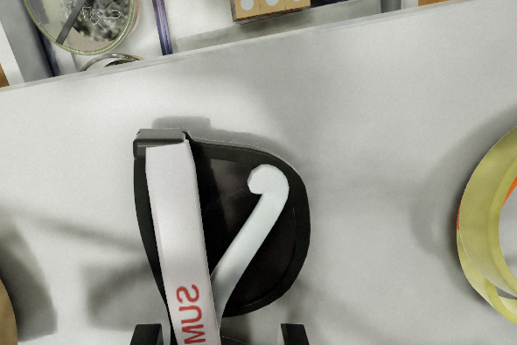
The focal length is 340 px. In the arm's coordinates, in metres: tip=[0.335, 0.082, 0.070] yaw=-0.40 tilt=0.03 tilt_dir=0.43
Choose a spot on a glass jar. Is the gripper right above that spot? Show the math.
Glass jar: pixel (40, 12)
Where the gripper would land: (219, 311)
Gap right in the image ≈ -0.131 m
Gap up in the image ≈ 0.100 m
Image right, in the arm's axes = (cos(yaw), sin(yaw)) = (cos(-0.40), sin(-0.40)) = (0.921, -0.389)
Image up, in the arm's axes = (-sin(yaw), cos(yaw)) = (0.389, 0.921)
Move = gap right · image right + gap up · image up = -0.131 · (0.921, -0.389) + 0.100 · (0.389, 0.921) = (-0.082, 0.143) m
Target = tip + move = (0.335, 0.082) + (-0.082, 0.143) = (0.253, 0.225) m
Length of the move = √((-0.082)² + 0.143²) = 0.165 m
Lined up (within 0.02 m)? 0.165 ≥ 0.02, so no
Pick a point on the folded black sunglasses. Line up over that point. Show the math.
Folded black sunglasses: pixel (211, 218)
Where the gripper would land: (219, 311)
Gap right in the image ≈ -0.002 m
Gap up in the image ≈ 0.035 m
Image right, in the arm's axes = (cos(yaw), sin(yaw)) = (cos(-0.40), sin(-0.40)) = (0.921, -0.389)
Image up, in the arm's axes = (-sin(yaw), cos(yaw)) = (0.389, 0.921)
Move = gap right · image right + gap up · image up = -0.002 · (0.921, -0.389) + 0.035 · (0.389, 0.921) = (0.012, 0.033) m
Target = tip + move = (0.335, 0.082) + (0.012, 0.033) = (0.347, 0.115) m
Length of the move = √(0.012² + 0.033²) = 0.035 m
Lined up to begin with (within 0.02 m)? 0.035 ≥ 0.02, so no
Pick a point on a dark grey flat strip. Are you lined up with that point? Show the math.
Dark grey flat strip: pixel (61, 39)
Where the gripper would land: (219, 311)
Gap right in the image ≈ -0.114 m
Gap up in the image ≈ 0.081 m
Image right, in the arm's axes = (cos(yaw), sin(yaw)) = (cos(-0.40), sin(-0.40)) = (0.921, -0.389)
Image up, in the arm's axes = (-sin(yaw), cos(yaw)) = (0.389, 0.921)
Move = gap right · image right + gap up · image up = -0.114 · (0.921, -0.389) + 0.081 · (0.389, 0.921) = (-0.073, 0.119) m
Target = tip + move = (0.335, 0.082) + (-0.073, 0.119) = (0.262, 0.201) m
Length of the move = √((-0.073)² + 0.119²) = 0.140 m
Lined up (within 0.02 m)? 0.140 ≥ 0.02, so no
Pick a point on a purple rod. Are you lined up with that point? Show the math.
Purple rod: pixel (162, 27)
Where the gripper would land: (219, 311)
Gap right in the image ≈ -0.046 m
Gap up in the image ≈ 0.090 m
Image right, in the arm's axes = (cos(yaw), sin(yaw)) = (cos(-0.40), sin(-0.40)) = (0.921, -0.389)
Image up, in the arm's axes = (-sin(yaw), cos(yaw)) = (0.389, 0.921)
Move = gap right · image right + gap up · image up = -0.046 · (0.921, -0.389) + 0.090 · (0.389, 0.921) = (-0.007, 0.101) m
Target = tip + move = (0.335, 0.082) + (-0.007, 0.101) = (0.328, 0.183) m
Length of the move = √((-0.007)² + 0.101²) = 0.101 m
Lined up (within 0.02 m)? 0.101 ≥ 0.02, so no
